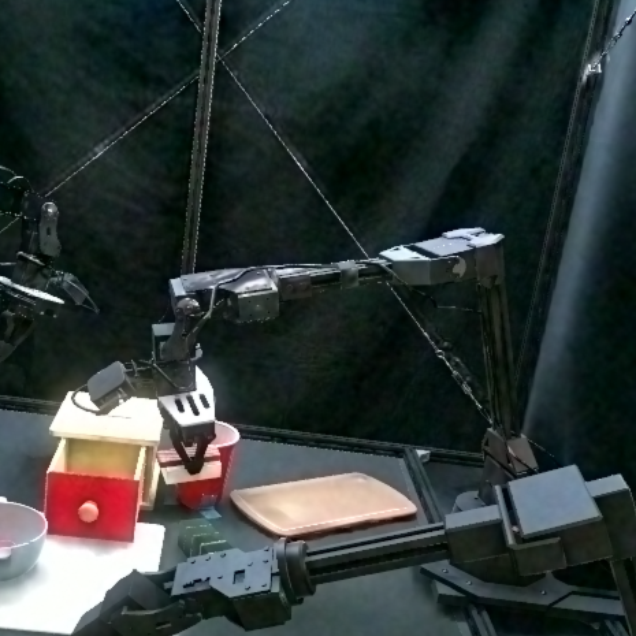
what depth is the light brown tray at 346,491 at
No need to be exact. 1.4 m
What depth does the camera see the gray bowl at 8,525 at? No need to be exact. 1.1 m
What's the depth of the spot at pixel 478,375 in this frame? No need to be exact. 1.6 m
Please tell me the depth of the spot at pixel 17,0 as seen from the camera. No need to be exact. 1.4 m
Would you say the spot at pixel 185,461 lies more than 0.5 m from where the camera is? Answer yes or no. yes
